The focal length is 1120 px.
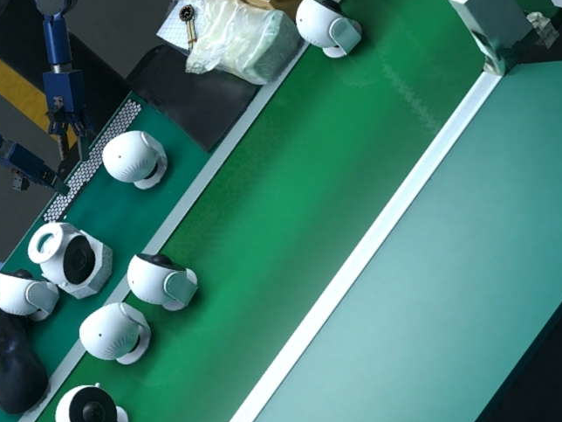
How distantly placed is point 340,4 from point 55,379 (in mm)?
945

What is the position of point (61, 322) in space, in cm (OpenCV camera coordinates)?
(-44.8, 22.8, 227.9)

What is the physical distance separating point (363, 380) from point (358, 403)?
1.52 inches

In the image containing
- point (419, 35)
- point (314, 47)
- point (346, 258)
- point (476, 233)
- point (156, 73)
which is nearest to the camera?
point (476, 233)

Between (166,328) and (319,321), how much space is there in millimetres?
344

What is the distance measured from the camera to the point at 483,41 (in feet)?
6.279

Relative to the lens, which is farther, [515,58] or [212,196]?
[212,196]

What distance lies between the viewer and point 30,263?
2421 mm

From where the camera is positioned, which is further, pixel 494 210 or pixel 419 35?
pixel 419 35

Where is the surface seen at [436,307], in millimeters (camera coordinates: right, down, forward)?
(251, 155, 1825)

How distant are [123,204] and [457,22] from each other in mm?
782

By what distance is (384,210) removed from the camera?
1.969m

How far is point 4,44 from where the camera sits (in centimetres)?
253.5

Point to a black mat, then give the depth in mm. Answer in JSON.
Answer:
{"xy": [222, 96], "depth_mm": 2328}

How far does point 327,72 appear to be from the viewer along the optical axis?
2211 mm

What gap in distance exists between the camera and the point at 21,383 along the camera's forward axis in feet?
7.120

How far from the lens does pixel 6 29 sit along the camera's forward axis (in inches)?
98.64

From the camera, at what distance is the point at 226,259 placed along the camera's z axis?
6.959ft
